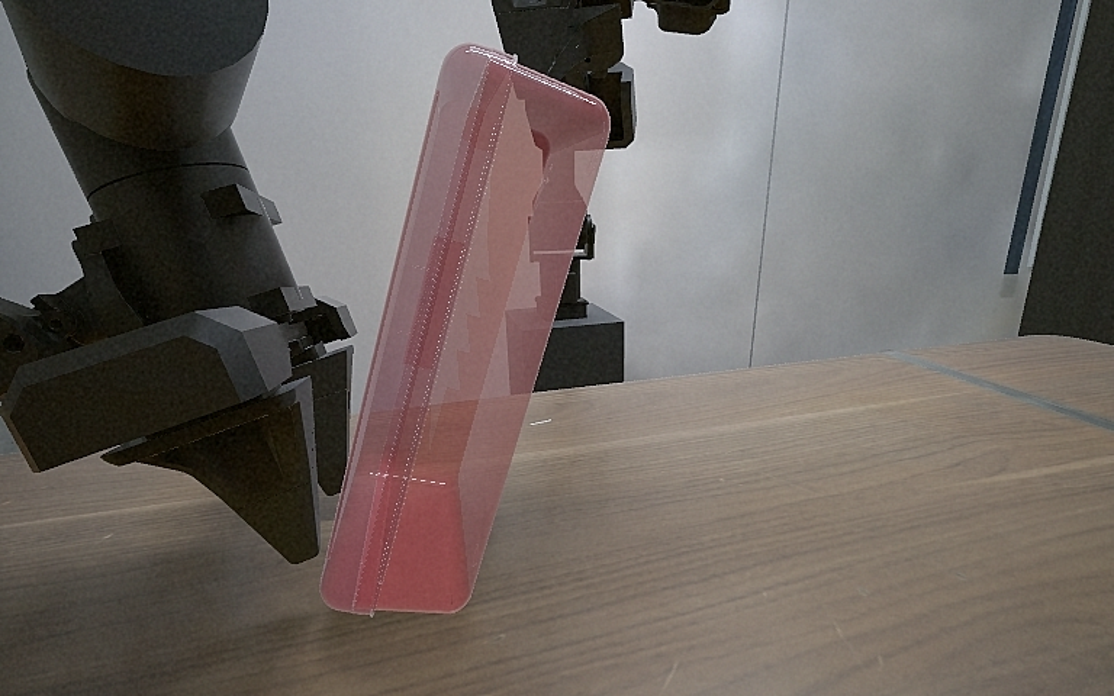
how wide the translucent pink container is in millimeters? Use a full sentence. The real-world width of the translucent pink container is close to 55 millimeters.
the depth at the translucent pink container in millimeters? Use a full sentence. The distance between the camera and the translucent pink container comes out to 187 millimeters.
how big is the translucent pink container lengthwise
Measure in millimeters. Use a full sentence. End to end, the translucent pink container spans about 192 millimeters.
